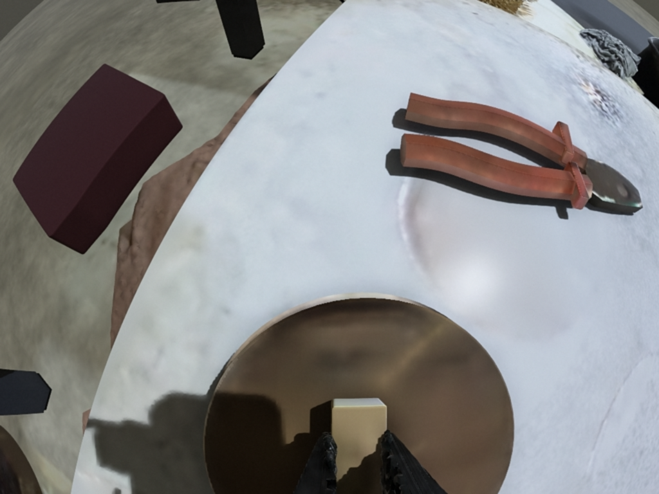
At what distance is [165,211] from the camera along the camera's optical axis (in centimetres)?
31.9

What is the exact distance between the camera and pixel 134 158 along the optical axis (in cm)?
32.7

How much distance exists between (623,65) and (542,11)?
28.3cm

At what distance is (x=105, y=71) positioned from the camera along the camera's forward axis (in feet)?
1.166

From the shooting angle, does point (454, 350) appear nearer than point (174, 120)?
Yes

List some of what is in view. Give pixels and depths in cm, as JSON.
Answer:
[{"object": "dark red block", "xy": [113, 103], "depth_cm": 32.1}, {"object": "red handled pliers", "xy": [616, 196], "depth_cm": 13.4}]

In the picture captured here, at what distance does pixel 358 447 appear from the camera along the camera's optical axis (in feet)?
0.228

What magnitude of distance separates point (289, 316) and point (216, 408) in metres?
0.040

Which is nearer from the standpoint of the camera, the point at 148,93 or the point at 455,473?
the point at 455,473

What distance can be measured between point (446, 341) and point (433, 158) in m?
0.087

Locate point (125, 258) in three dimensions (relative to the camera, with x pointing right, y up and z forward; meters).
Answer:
(-0.244, -0.014, 0.309)

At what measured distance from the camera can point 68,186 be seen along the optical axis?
27.7cm

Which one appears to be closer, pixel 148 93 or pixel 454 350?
pixel 454 350

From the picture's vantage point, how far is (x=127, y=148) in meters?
0.307

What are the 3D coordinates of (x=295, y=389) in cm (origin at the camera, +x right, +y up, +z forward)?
(-1.0, -4.4, 8.8)

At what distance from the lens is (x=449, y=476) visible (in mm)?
76

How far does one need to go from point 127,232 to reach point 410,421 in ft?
1.205

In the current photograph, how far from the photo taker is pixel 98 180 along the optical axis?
0.287 meters
